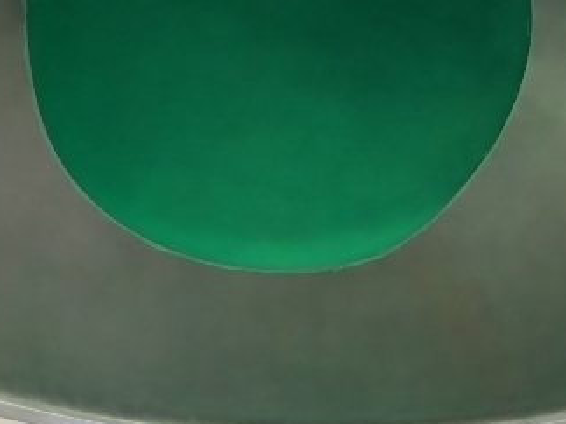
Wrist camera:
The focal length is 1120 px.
What is the distance between the camera and pixel (479, 417) in cm?
Answer: around 19.7 cm
Report the point-to-point distance between pixel (459, 314) and pixel (32, 305). In cm, please.
Answer: around 7.6 cm
distance camera pixel (291, 403)
In cm, please.
Answer: around 20.5 cm
Q: distance between pixel (116, 288) and pixel (291, 403) in cm?
Answer: around 3.8 cm
Give an estimate of the distance between pixel (360, 270) and pixel (318, 400). In cm, please.
Answer: around 2.5 cm
Range to pixel (116, 288) in cm?
Answer: around 20.1 cm
Please tell me the depth of pixel (318, 400) as seen from the camera. In cm, please.
Answer: around 20.5 cm
